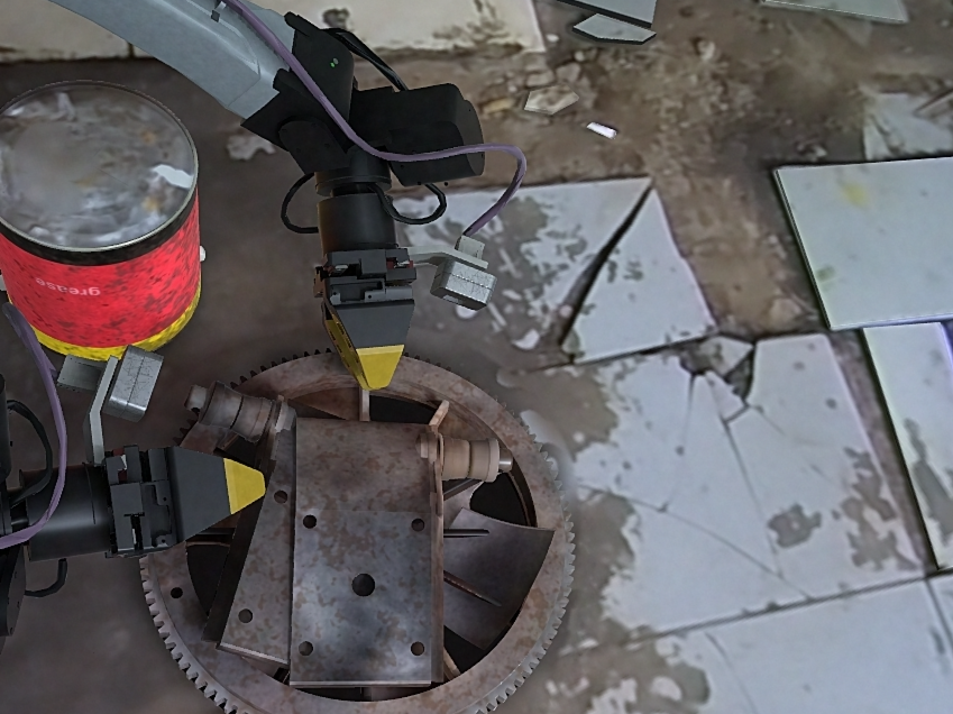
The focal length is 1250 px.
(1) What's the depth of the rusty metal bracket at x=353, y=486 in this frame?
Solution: 91.3 centimetres, roughly.
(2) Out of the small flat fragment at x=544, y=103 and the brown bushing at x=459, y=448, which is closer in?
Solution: It's the brown bushing.
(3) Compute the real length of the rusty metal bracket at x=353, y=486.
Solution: Maybe 19.9 centimetres.
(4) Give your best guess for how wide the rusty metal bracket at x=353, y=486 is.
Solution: Close to 10.8 centimetres.
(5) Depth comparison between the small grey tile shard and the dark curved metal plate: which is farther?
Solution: The small grey tile shard is deeper.
